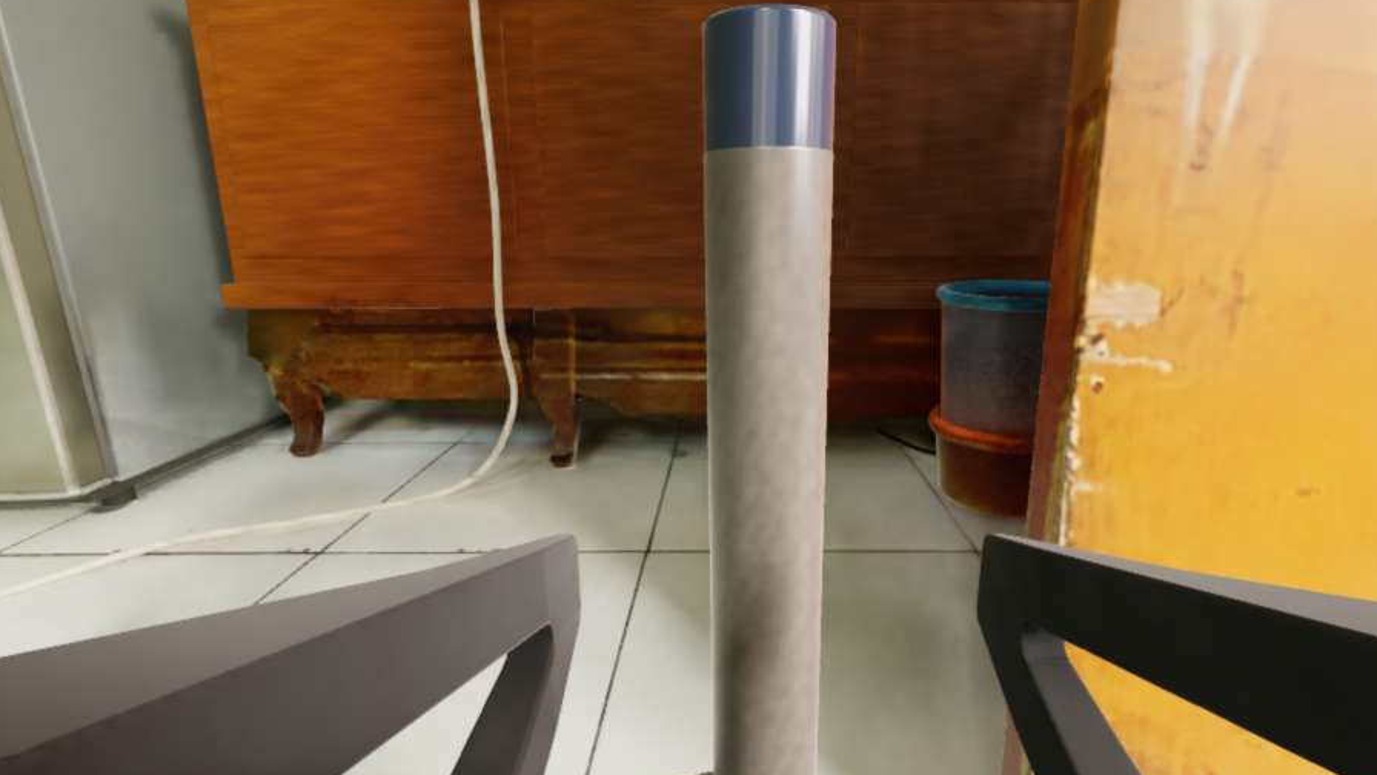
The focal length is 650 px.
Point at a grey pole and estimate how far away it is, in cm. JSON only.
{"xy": [776, 545], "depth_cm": 12.7}
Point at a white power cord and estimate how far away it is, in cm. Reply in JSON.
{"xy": [165, 543], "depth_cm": 79.5}
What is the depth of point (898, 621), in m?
0.65
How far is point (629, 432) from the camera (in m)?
1.24
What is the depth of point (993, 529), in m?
0.84
